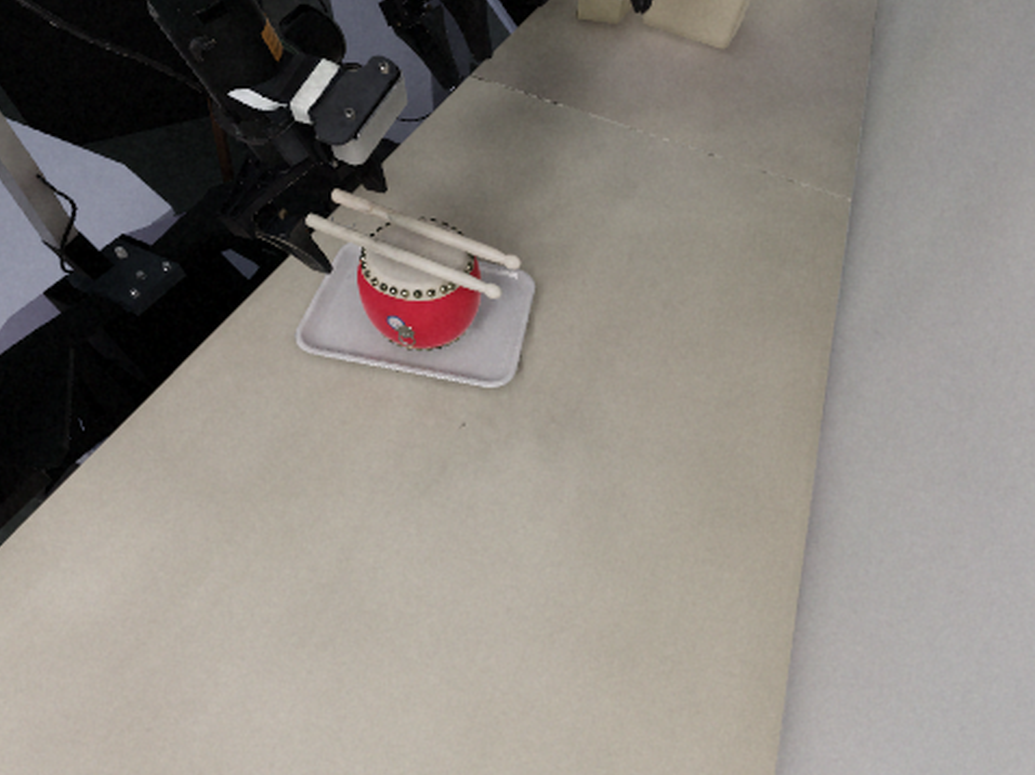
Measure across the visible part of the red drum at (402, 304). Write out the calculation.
True size ~ 12.4 cm
Opposite edges: (357, 287), (465, 328)
Size in pixels = sqrt((465 - 357)**2 + (328 - 287)**2) = 116 px
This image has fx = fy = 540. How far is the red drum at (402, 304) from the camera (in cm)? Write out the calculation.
Depth = focal length * true size / size in pixels = 540 * 12.4 / 116 = 57.7 cm
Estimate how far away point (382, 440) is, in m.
0.579
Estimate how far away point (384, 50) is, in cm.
162.6
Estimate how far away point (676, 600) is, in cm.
52.2
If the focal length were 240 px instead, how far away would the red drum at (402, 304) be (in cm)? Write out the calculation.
Depth = focal length * true size / size in pixels = 240 * 12.4 / 116 = 25.7 cm
